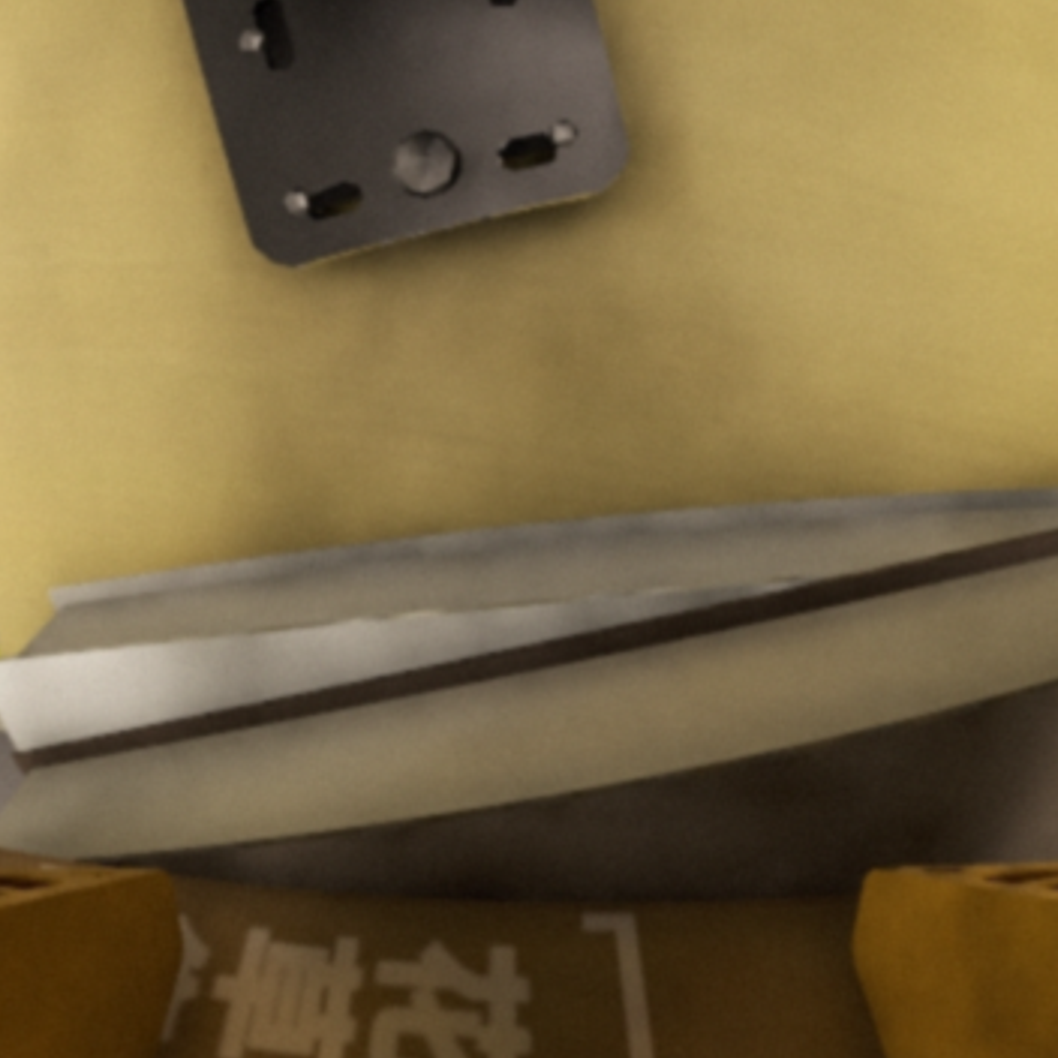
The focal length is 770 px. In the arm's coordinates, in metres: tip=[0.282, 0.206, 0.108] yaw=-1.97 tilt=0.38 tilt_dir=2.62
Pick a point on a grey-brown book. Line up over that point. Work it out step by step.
Grey-brown book: at (542, 801)
Where the gripper would land: (524, 870)
Error right in the image ~ 0.002 m
Error up in the image ~ 0.013 m
Image right, in the arm's axes = (cos(yaw), sin(yaw)) = (cos(-1.97), sin(-1.97)) = (-0.389, -0.921)
Image up, in the arm's axes = (-sin(yaw), cos(yaw)) = (0.921, -0.389)
Move = error right * image right + error up * image up = 0.002 * (-0.389, -0.921) + 0.013 * (0.921, -0.389) = (0.011, -0.007) m
New position = tip + move = (0.282, 0.206) + (0.011, -0.007) = (0.293, 0.199) m
Distance to move = sqrt(0.011**2 + (-0.007)**2) = 0.013 m
Lined up before the move (within 0.02 m)? 0.013 < 0.02, so yes
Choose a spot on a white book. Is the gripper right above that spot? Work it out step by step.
White book: at (226, 662)
Where the gripper would land: (524, 870)
Error right in the image ~ -0.059 m
Error up in the image ~ 0.007 m
Image right, in the arm's axes = (cos(yaw), sin(yaw)) = (cos(-1.97), sin(-1.97)) = (-0.389, -0.921)
Image up, in the arm's axes = (-sin(yaw), cos(yaw)) = (0.921, -0.389)
Move = error right * image right + error up * image up = -0.059 * (-0.389, -0.921) + 0.007 * (0.921, -0.389) = (0.029, 0.052) m
New position = tip + move = (0.282, 0.206) + (0.029, 0.052) = (0.311, 0.258) m
Distance to move = sqrt(0.029**2 + 0.052**2) = 0.060 m
Lined up (within 0.02 m)? 0.060 >= 0.02, so no
